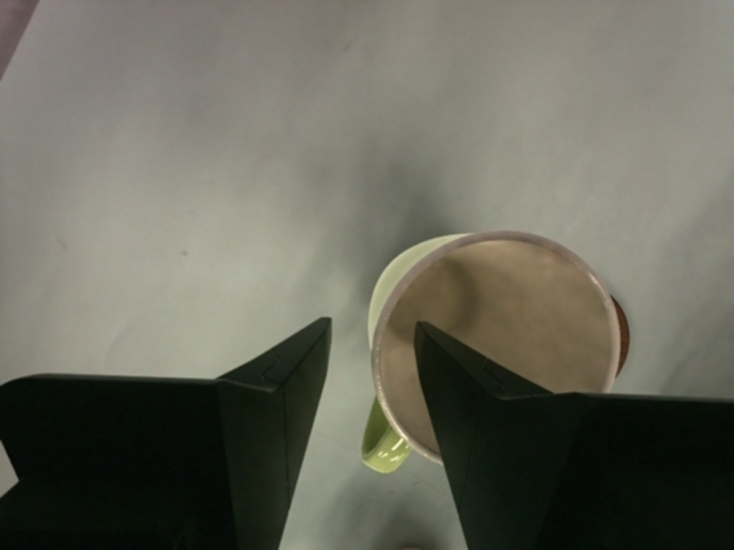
### Need depth of point <557, 376> from the camera. Tell me briefly.
Measured from the camera, point <557, 376> is 0.115 m away.

### the camera and point <381, 399> less than 0.2 m apart?
yes

### Checking: how far is point <472, 418> from point <381, 399>? Tell me briefly.
Going straight from point <472, 418> to point <381, 399> covers 0.036 m.

### Distance from camera to point <453, 283>: does it exceed 0.4 m?
no

